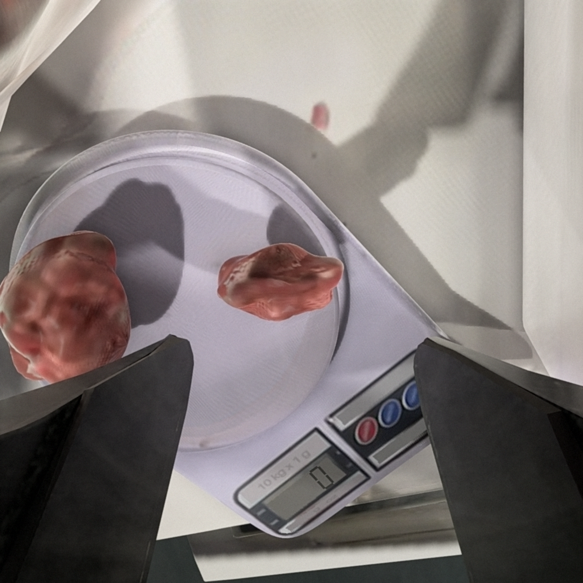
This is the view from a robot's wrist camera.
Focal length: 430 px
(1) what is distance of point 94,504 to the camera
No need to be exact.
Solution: 0.06 m
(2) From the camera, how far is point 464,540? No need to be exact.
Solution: 0.09 m
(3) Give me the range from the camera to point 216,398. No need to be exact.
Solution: 0.21 m
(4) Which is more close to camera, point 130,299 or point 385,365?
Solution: point 130,299
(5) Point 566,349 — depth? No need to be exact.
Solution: 0.18 m
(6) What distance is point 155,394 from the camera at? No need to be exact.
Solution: 0.09 m
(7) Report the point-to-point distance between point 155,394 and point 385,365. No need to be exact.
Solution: 0.15 m
